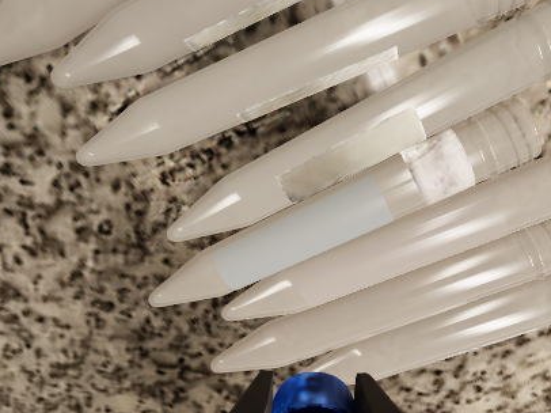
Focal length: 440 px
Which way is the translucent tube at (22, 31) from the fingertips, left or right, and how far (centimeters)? 6.5 cm left
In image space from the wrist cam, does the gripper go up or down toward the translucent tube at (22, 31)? up
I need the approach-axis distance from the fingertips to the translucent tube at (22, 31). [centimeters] 2.8 cm
